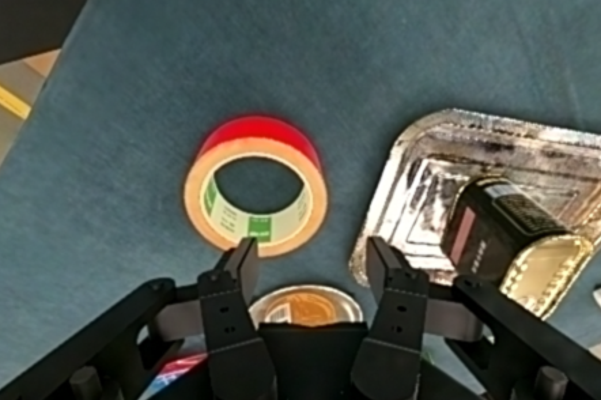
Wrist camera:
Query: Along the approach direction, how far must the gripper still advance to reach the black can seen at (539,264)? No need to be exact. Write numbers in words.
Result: six centimetres
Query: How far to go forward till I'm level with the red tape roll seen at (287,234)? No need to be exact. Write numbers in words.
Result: nine centimetres
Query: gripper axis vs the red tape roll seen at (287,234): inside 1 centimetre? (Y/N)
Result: N
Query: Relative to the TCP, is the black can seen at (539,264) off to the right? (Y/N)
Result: Y
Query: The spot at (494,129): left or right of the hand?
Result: right
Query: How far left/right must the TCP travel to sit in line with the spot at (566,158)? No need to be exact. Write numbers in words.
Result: twenty-two centimetres to the right
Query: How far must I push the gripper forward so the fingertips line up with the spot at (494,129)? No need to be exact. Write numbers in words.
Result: eleven centimetres
